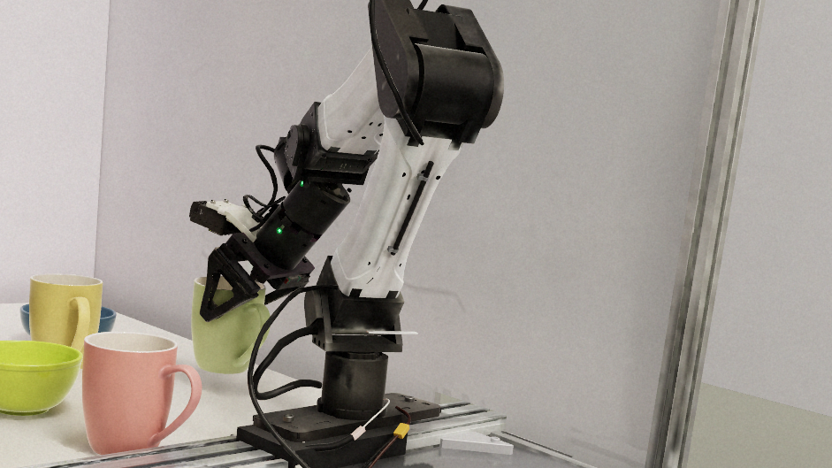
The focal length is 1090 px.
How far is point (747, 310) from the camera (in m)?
1.87
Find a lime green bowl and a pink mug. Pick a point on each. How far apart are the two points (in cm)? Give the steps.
Lime green bowl: pixel (34, 378), depth ≈ 104.9 cm
Pink mug: pixel (125, 410), depth ≈ 96.7 cm
Gap in the image plane ≈ 11.4 cm
Depth gap = 104.9 − 96.7 = 8.2 cm
Distance = √(gap in the image plane² + depth gap²) = √(11.4² + 8.2²) = 14.0 cm
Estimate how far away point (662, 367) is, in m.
1.04
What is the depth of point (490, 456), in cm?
113.1
